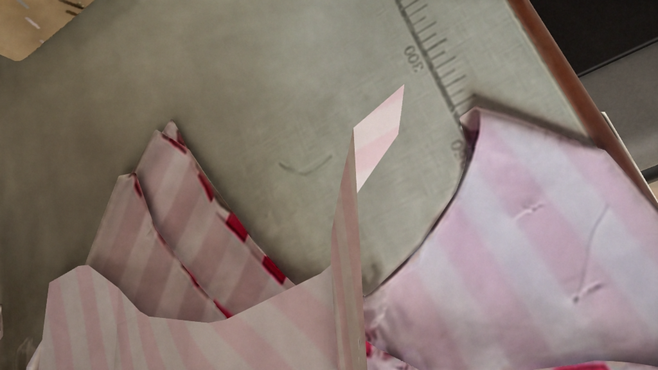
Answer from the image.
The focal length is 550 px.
Q1. Q: distance between point x=48, y=0 and point x=247, y=246? [centimeters]
A1. 21.6

Q2. Checking: how far is point x=592, y=227 from point x=209, y=246? [centimeters]
A2. 17.0

Q3. Checking: how far is point x=209, y=246 from my camera right now? [centimeters]
A3. 26.9

Q4. distance camera point x=247, y=246
[centimeters]
A4. 25.9

Q5. Going by depth from the camera, is point x=592, y=227 the nearer one relative to point x=157, y=244? (Y/N)
A5. Y

Q6. If I'm looking through this camera, how far away is point x=530, y=263? [centimeters]
A6. 20.4

